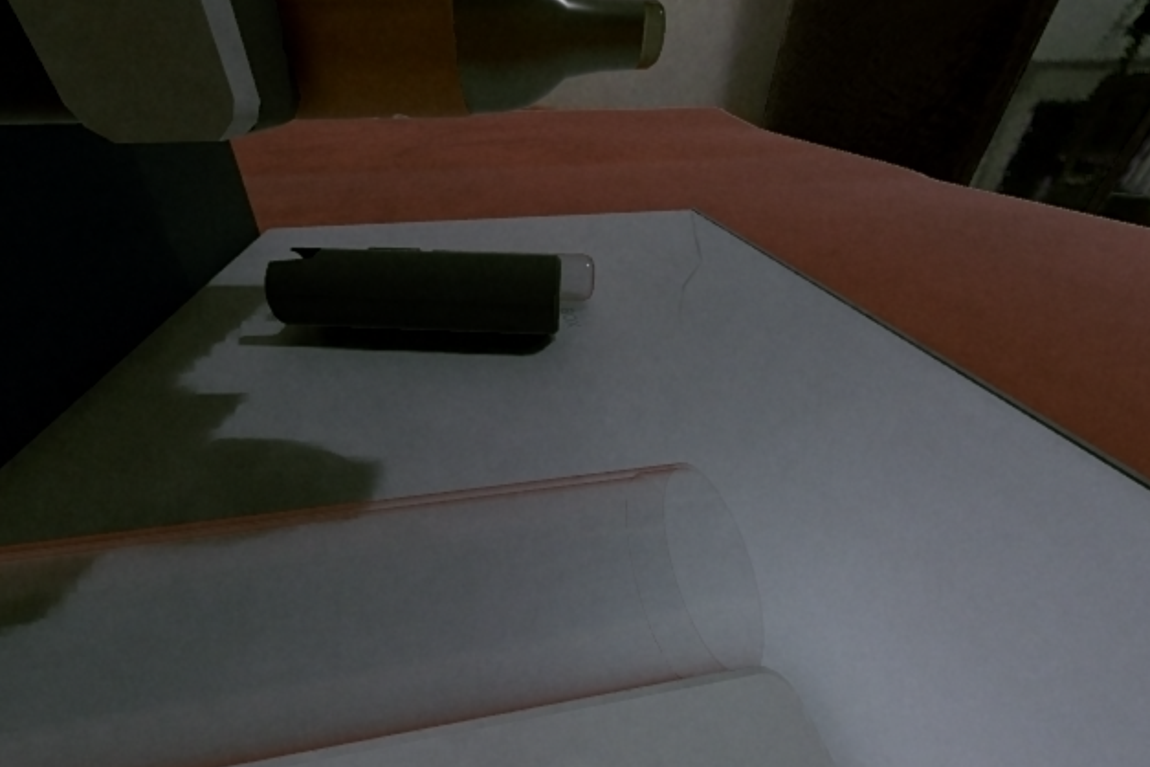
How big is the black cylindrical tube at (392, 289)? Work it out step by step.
Physical size ≈ 9.0 cm
Edges: (264, 286), (560, 294)
Size in pixels = √((560 − 264)² + (294 − 286)²) = 296 px
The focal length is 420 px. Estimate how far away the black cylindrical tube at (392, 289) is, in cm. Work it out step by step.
Depth = focal length × physical size / size in pixels = 420 × 9.0 / 296 = 12.8 cm
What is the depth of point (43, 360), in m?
0.11
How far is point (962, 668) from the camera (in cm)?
6.3
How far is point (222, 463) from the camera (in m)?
0.10
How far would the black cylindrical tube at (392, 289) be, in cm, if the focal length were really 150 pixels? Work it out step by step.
Depth = focal length × physical size / size in pixels = 150 × 9.0 / 296 = 4.6 cm
